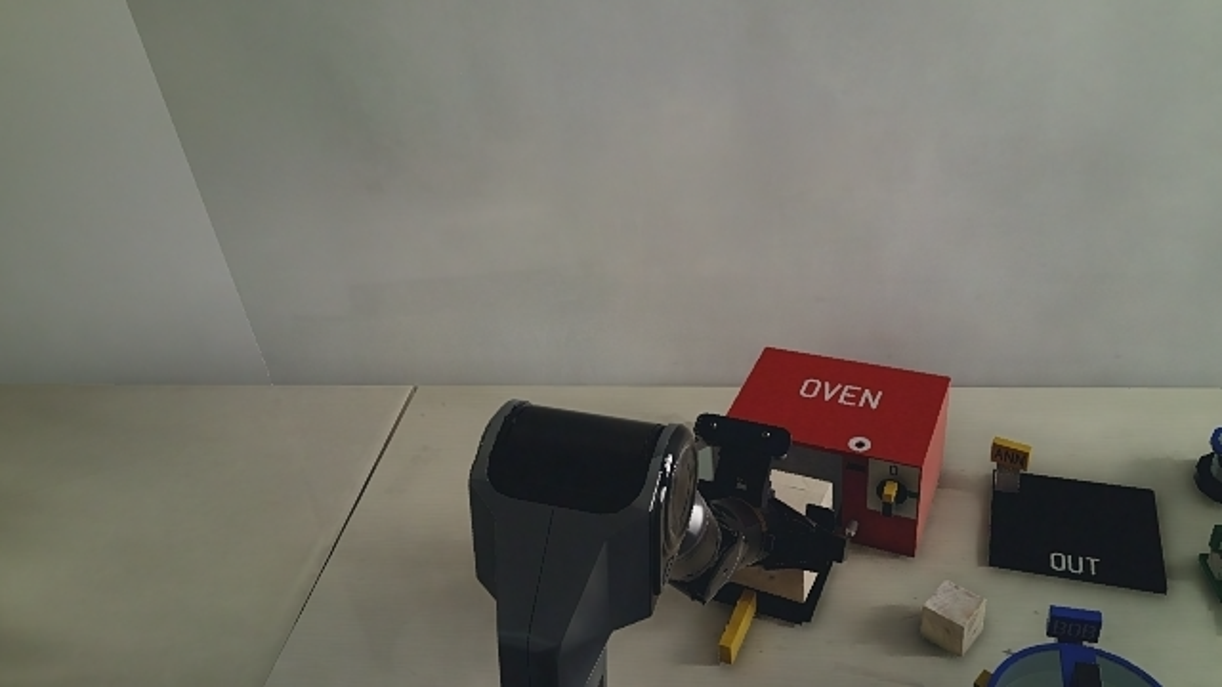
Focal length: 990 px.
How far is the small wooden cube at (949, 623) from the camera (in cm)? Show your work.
Real size ≈ 5.4 cm
Edge pixels: (939, 644), (967, 589)
Size in the image = sqrt((967 - 939)^2 + (644 - 589)^2) = 62 px
Depth = focal length * real size / size in the image = 990 * 5.4 / 62 = 86.2 cm
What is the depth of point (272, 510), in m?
1.128
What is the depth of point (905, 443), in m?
0.917
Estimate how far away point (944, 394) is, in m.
0.970
